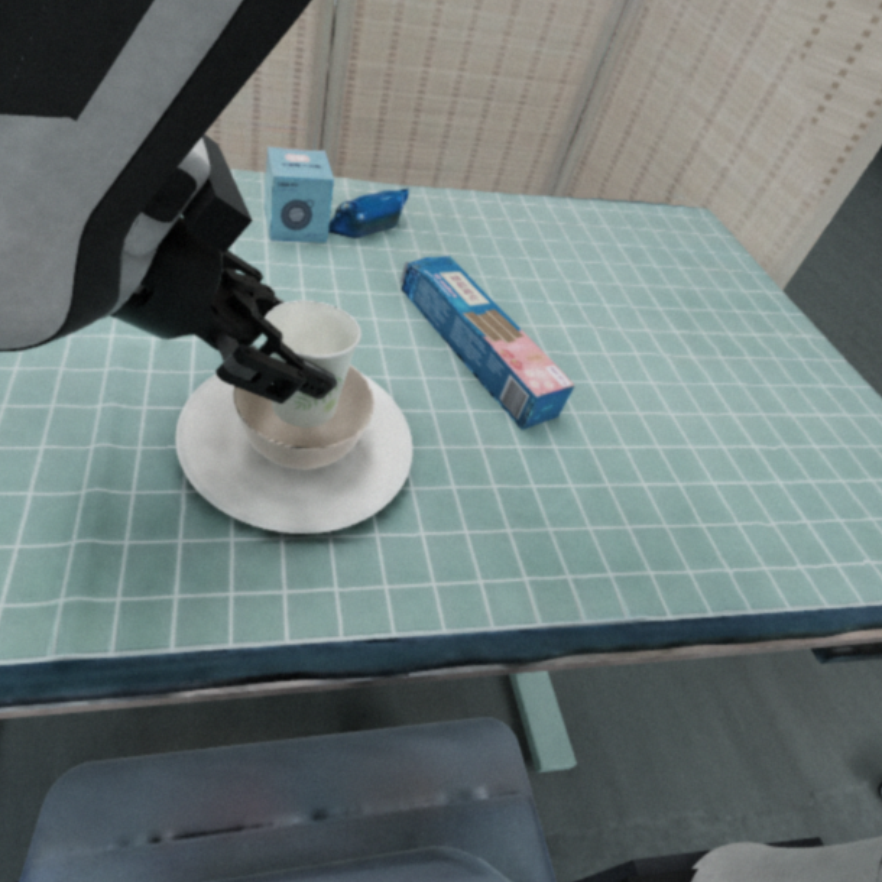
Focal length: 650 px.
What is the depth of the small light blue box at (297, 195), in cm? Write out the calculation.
Physical span ≈ 10.6 cm
Edges: (295, 241), (301, 150)
Span in the image = sqrt((301 - 295)^2 + (241 - 150)^2) = 91 px
Depth = focal length * physical span / span in the image = 650 * 10.6 / 91 = 75.7 cm
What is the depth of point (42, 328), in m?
0.236
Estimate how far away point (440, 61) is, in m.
1.097
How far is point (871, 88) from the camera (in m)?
0.943
